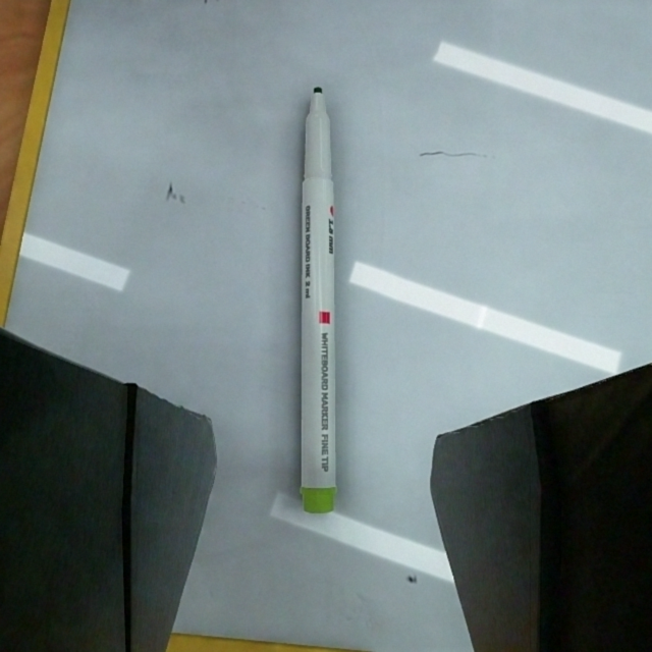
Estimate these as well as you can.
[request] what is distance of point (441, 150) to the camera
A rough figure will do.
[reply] About 0.17 metres.
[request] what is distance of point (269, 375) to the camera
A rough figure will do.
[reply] About 0.16 metres.
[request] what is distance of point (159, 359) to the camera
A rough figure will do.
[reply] About 0.16 metres.
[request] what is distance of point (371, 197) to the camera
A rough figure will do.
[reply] About 0.17 metres.
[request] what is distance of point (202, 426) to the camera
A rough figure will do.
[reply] About 0.09 metres.
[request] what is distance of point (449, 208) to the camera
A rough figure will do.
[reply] About 0.17 metres.
